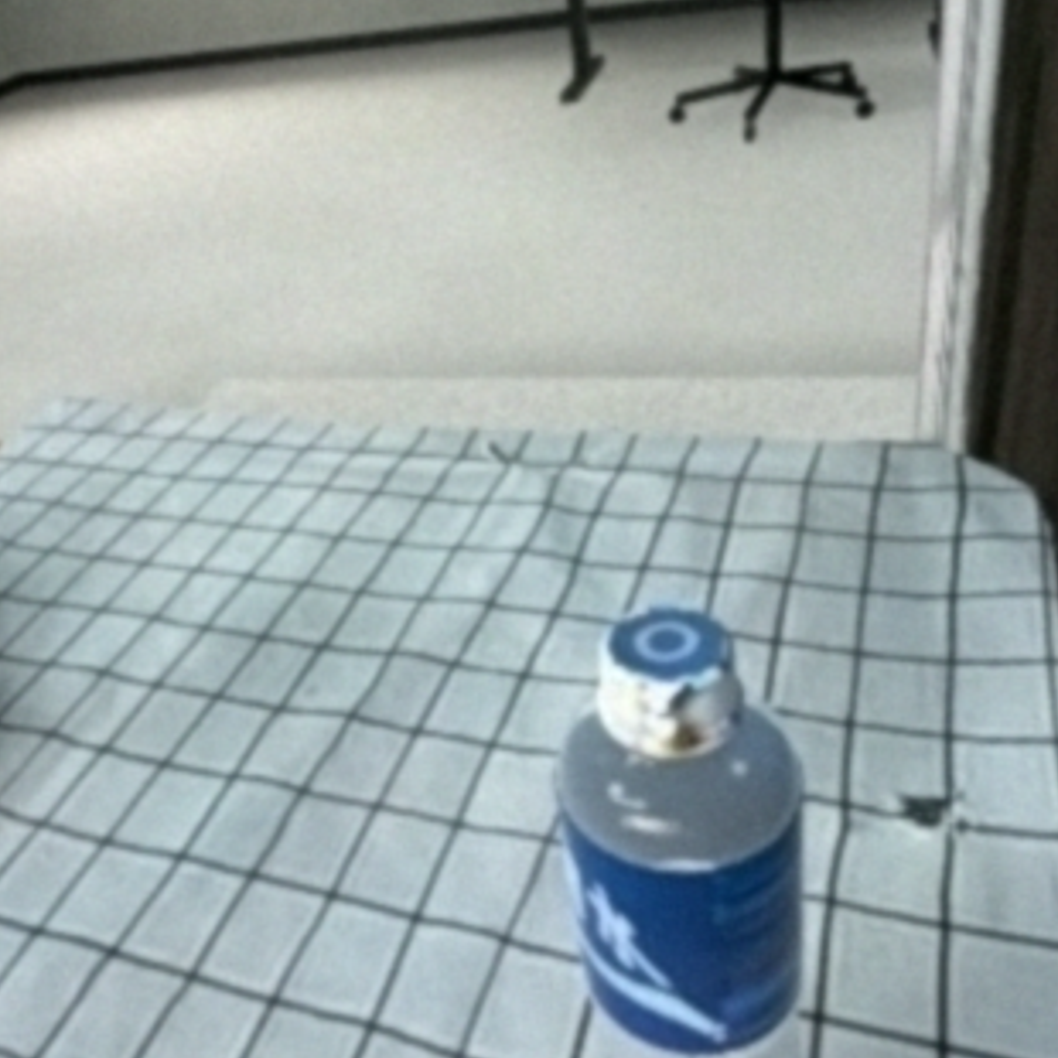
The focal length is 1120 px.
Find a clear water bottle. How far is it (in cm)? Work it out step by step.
Location: (718, 1042)
Endpoints: (580, 959), (805, 954)
Size in the image = sqrt((805 - 580)^2 + (959 - 954)^2) = 225 px
Real size: about 5.8 cm
Distance = focal length * real size / size in the image = 1120 * 5.8 / 225 = 28.9 cm
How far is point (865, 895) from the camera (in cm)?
42.3
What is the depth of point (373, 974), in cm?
42.8
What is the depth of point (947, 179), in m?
0.697
